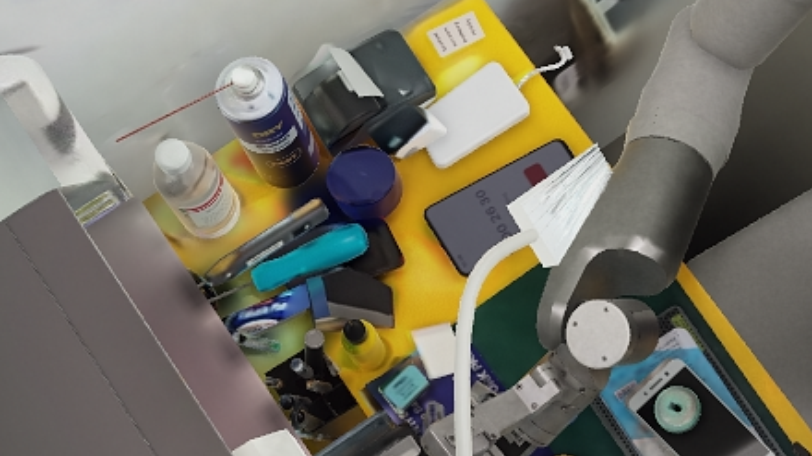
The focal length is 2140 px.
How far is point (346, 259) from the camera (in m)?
2.087
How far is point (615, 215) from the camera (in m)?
1.865
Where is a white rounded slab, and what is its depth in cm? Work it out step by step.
Pixel: (469, 113)
Opposite edges: (426, 149), (514, 84)
Size in the image = sqrt((514 - 426)**2 + (149 - 84)**2) = 109 px
Actual size ~ 11.0 cm
Distance from the camera = focal length * actual size / size in the image = 2140 * 11.0 / 109 = 216.0 cm
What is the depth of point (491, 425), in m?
1.776
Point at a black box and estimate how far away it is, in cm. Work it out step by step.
Pixel: (346, 117)
Opposite edges: (306, 117), (414, 54)
Size in the image = sqrt((414 - 306)**2 + (117 - 54)**2) = 125 px
Actual size ~ 12.6 cm
Distance from the camera = focal length * actual size / size in the image = 2140 * 12.6 / 125 = 215.7 cm
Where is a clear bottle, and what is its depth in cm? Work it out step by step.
Pixel: (209, 211)
Opposite edges: (171, 209), (224, 175)
Size in the image = sqrt((224 - 171)**2 + (209 - 175)**2) = 63 px
Actual size ~ 6.0 cm
Distance from the camera = focal length * actual size / size in the image = 2140 * 6.0 / 63 = 203.8 cm
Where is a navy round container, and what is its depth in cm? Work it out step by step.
Pixel: (355, 192)
Opposite edges: (327, 182), (401, 182)
Size in the image = 401 - 327 = 74 px
Actual size ~ 7.4 cm
Distance from the camera = focal length * actual size / size in the image = 2140 * 7.4 / 74 = 214.0 cm
